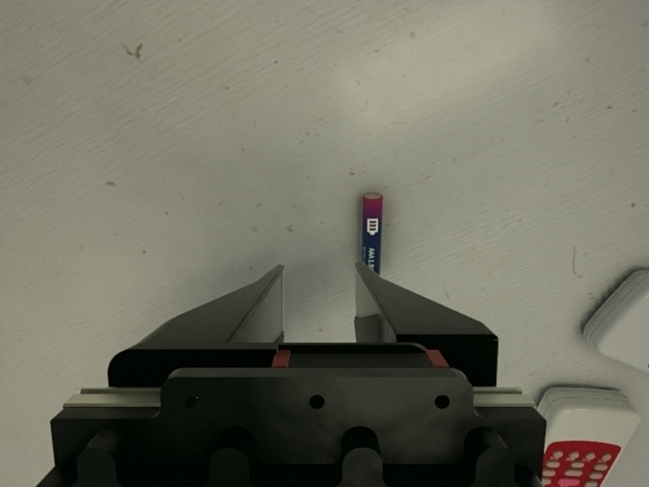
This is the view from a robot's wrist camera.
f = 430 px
I want to know how far the navy pink battery at x=371, y=253 is from the spot at pixel x=205, y=166.
9.0 centimeters

I'd like to know which is nearer the camera: the spot at pixel x=484, y=18 or the navy pink battery at x=371, y=253.
the spot at pixel x=484, y=18

Please report the distance between the lens and the spot at pixel x=205, y=166.
20.4 centimeters

Using depth, how far is the spot at pixel x=111, y=210 from the spot at pixel x=564, y=30?
22.0 centimeters

Which one's further back, the spot at pixel x=347, y=473 or the spot at pixel x=111, y=210?
the spot at pixel x=111, y=210

Check which of the spot at pixel x=533, y=321 and the spot at pixel x=564, y=30 is farther from the camera.
the spot at pixel x=533, y=321

What's the camera's distance to the spot at pixel x=252, y=276?
23.2 centimeters

